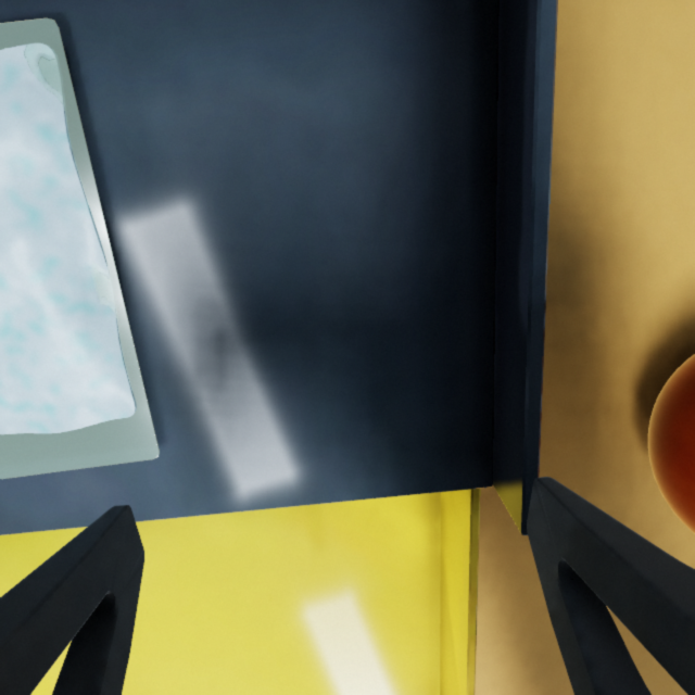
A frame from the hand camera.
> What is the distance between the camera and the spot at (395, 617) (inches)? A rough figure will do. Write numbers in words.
Nine inches.
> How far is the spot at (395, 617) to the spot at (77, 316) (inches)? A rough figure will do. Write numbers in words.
Seven inches.
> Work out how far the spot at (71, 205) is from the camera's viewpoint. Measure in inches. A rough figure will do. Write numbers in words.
Five inches.
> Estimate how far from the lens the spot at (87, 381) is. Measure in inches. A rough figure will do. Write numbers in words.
Six inches.
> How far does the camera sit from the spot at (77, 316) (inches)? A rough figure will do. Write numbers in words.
Five inches.
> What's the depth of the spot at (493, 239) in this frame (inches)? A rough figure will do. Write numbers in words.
Six inches.
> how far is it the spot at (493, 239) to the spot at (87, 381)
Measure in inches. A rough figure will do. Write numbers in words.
Four inches.
